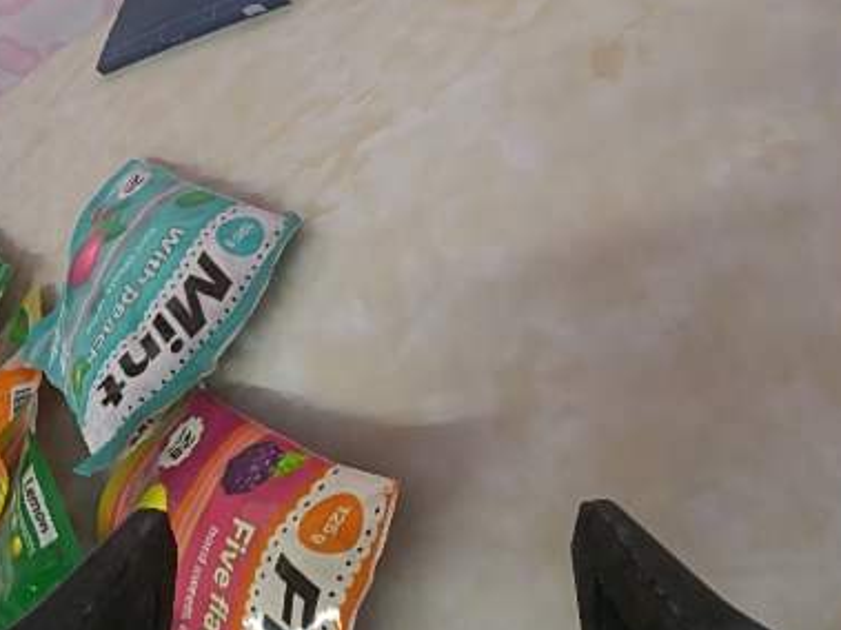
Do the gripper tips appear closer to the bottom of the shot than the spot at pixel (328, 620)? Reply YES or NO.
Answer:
NO
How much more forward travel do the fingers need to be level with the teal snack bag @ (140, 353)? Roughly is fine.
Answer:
around 13 centimeters
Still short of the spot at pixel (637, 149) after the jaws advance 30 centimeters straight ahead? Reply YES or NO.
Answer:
NO
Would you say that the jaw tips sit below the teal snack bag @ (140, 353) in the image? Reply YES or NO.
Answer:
YES
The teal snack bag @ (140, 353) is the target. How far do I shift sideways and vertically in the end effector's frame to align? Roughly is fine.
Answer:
9 centimeters left; 6 centimeters down
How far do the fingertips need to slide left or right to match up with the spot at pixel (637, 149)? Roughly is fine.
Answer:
10 centimeters right
